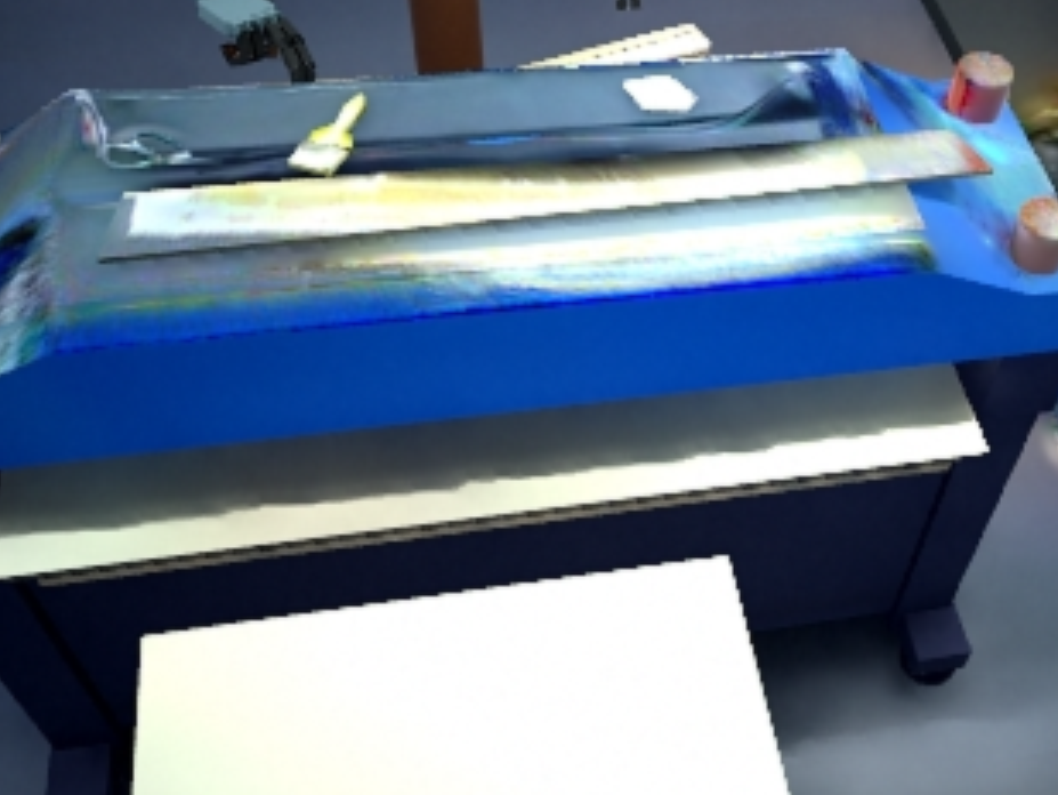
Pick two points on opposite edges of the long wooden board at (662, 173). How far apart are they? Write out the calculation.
True span: about 121.0 cm
Opposite edges: (110, 229), (965, 143)
Span in pixels = sqrt((965 - 110)^2 + (229 - 143)^2) = 859 px
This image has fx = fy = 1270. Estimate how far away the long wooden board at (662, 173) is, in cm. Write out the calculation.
Distance from the camera = focal length * true span / span in pixels = 1270 * 121.0 / 859 = 178.9 cm
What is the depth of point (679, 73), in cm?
199.0
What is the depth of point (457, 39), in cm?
283.4
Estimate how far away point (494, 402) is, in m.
1.804
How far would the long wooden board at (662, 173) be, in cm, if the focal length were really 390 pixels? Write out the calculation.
Distance from the camera = focal length * true span / span in pixels = 390 * 121.0 / 859 = 54.9 cm
